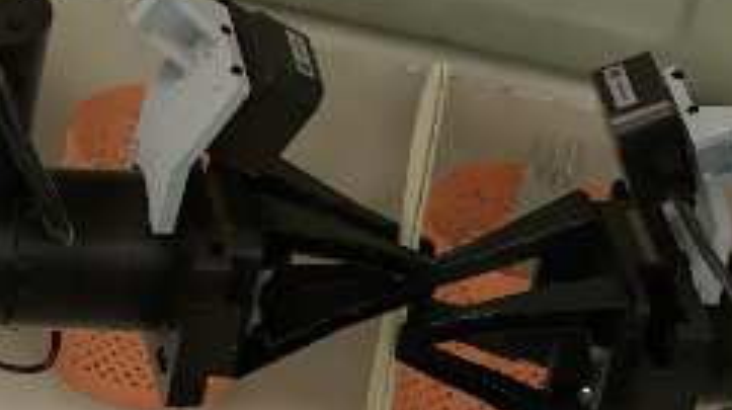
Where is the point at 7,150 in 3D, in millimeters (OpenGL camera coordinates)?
(-122, 19, -1894)

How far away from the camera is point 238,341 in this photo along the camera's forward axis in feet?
6.41

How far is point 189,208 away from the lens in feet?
6.32

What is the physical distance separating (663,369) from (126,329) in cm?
19.0

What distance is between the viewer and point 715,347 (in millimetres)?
1995

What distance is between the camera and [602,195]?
2.34 meters

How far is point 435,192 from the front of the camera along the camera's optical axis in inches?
91.69

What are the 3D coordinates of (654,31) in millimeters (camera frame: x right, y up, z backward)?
(125, 75, -2422)

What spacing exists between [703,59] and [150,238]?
549 millimetres

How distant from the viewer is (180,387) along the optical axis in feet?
6.33

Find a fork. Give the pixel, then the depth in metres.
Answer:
[533,189], 2.346 metres

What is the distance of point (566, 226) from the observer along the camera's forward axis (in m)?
2.01

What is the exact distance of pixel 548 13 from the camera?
7.957ft
